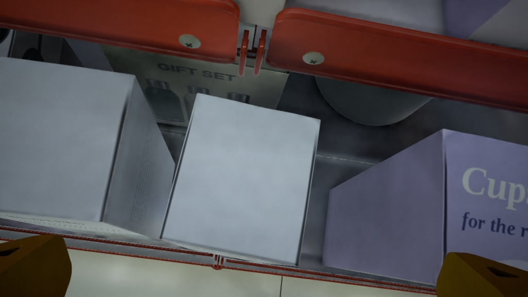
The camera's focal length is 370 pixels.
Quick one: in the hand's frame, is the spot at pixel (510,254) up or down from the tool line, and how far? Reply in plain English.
The gripper should go 0.099 m down.
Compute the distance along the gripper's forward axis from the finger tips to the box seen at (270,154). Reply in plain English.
It's 0.143 m.
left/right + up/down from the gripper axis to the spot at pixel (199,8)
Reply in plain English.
Go 0.028 m left and 0.043 m up.
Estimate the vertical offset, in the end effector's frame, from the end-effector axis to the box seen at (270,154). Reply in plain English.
It's 0.056 m down.
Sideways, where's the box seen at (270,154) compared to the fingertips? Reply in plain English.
Just about 0.003 m right.
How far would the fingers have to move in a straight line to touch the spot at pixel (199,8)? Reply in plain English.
Close to 0.115 m.
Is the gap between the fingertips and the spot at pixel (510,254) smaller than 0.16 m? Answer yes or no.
no
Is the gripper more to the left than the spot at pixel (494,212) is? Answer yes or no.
yes
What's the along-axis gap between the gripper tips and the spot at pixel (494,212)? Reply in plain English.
About 0.116 m along the axis.
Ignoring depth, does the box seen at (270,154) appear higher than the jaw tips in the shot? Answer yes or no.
Yes.
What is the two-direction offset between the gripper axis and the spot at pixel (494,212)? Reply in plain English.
Go 0.145 m right and 0.080 m down.
